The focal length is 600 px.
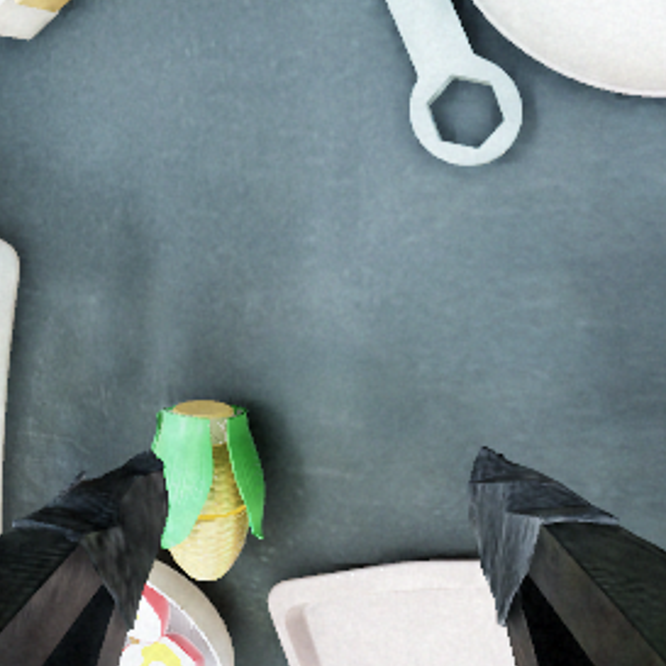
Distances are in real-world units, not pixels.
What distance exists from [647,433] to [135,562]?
0.637 ft

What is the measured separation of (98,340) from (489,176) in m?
0.185

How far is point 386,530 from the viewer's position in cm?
24.9

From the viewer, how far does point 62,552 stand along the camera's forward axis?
0.219 ft

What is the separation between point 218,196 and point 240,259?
0.027 metres

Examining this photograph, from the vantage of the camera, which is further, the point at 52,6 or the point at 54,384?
the point at 54,384

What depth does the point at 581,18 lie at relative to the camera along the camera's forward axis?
138mm

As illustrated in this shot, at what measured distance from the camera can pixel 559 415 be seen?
8.48 inches

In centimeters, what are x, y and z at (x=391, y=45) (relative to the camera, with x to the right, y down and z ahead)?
(2.1, -10.3, 19.9)

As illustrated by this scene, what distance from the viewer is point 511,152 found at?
0.648ft

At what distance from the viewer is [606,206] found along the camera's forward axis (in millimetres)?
192

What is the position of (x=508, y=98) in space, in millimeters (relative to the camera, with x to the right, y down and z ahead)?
(58, -78, 184)

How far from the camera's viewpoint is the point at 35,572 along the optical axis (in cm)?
6.2

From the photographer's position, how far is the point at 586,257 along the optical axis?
199 millimetres

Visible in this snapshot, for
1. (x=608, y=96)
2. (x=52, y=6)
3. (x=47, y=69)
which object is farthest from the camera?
(x=47, y=69)

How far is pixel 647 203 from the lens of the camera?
188 mm

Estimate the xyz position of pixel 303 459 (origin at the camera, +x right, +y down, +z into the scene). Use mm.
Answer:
(-12, 54, 252)

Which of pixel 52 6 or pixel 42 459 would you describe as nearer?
pixel 52 6

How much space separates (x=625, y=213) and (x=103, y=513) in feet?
0.615

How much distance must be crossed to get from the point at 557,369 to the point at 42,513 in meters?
0.184

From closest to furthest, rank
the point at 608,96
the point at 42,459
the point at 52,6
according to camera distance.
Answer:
the point at 608,96
the point at 52,6
the point at 42,459

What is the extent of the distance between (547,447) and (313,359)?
9.8 cm
